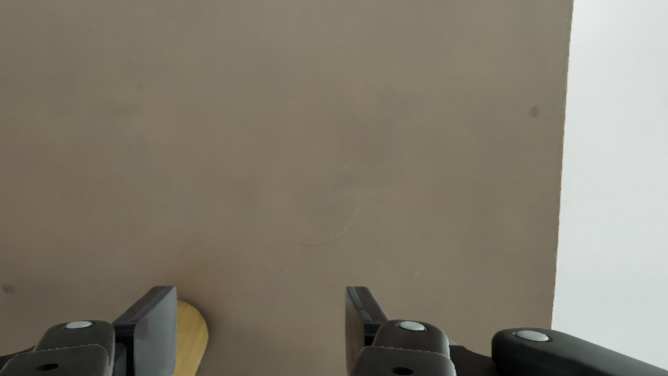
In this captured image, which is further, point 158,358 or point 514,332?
point 158,358

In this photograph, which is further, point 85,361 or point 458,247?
point 458,247

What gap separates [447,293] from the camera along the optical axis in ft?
1.807

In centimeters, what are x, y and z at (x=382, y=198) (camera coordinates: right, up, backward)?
(5.0, -1.0, -52.6)

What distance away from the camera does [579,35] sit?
51.0cm

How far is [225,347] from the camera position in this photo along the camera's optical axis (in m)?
0.546

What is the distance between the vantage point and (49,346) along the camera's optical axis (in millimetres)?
71

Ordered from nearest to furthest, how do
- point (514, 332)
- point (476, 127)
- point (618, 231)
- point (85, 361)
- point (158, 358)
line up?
point (85, 361) < point (514, 332) < point (158, 358) < point (476, 127) < point (618, 231)

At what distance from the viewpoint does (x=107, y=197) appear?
50.5 centimetres

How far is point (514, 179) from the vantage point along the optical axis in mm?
532

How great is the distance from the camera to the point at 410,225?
0.534 meters

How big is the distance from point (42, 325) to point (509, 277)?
523mm

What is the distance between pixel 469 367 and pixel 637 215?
0.553 meters

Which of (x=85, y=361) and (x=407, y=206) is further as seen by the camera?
(x=407, y=206)

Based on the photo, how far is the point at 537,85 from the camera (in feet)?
1.690

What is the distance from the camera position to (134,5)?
470mm

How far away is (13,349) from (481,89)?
23.33 inches

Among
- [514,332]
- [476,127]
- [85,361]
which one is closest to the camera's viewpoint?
[85,361]

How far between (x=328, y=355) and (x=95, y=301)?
0.880 ft

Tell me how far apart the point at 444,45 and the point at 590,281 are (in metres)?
0.302

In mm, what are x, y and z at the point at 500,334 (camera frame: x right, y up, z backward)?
(26, -23, -83)

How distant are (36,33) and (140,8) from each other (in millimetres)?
115

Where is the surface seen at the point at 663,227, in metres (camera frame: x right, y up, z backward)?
(0.348, -0.040, -0.554)
